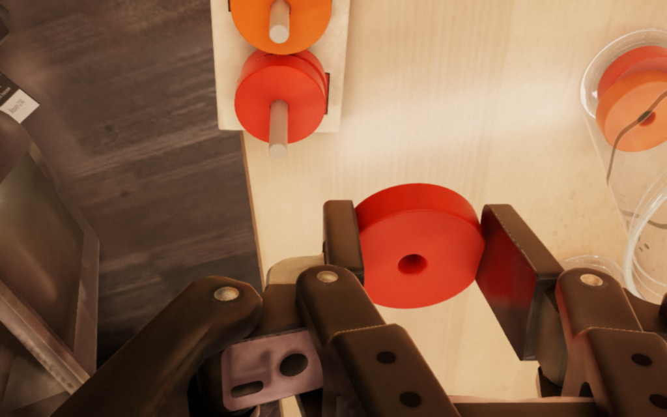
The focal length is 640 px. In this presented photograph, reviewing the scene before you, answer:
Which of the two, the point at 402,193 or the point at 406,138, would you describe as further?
the point at 406,138

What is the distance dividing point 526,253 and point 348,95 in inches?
6.85

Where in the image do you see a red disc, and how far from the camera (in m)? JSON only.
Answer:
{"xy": [308, 94], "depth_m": 0.256}

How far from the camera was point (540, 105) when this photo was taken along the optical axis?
0.994 ft

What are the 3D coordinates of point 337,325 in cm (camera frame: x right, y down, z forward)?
(0.1, 1.9, 10.2)

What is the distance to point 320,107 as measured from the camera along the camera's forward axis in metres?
0.26

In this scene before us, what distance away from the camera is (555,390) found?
125mm

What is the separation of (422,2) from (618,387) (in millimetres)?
213

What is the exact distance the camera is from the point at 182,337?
9.7 centimetres

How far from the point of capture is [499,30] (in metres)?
0.28

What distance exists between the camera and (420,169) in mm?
323

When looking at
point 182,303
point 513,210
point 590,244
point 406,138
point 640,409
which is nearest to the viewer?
point 640,409

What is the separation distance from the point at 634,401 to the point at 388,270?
0.09m

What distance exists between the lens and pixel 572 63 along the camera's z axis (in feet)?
0.95

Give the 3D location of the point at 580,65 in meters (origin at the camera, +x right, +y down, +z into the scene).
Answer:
(0.112, -0.065, 0.290)

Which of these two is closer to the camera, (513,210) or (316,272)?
(316,272)

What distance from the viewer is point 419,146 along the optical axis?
31.4 cm
